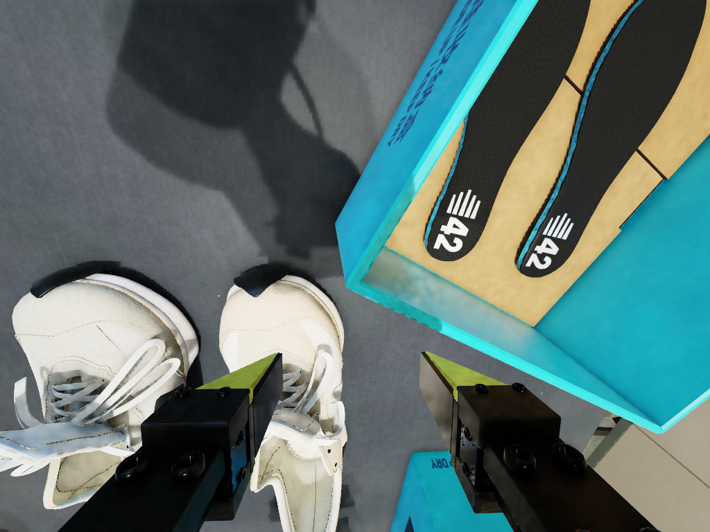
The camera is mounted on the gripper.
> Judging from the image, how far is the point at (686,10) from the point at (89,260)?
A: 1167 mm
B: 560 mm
B
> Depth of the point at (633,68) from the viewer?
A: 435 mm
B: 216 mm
B
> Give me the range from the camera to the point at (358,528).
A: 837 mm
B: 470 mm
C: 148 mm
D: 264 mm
B
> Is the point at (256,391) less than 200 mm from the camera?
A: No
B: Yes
B
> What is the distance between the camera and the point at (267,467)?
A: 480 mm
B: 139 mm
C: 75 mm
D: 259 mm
D
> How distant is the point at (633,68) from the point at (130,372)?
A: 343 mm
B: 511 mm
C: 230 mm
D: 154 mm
B
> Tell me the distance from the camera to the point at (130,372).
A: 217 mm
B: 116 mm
A
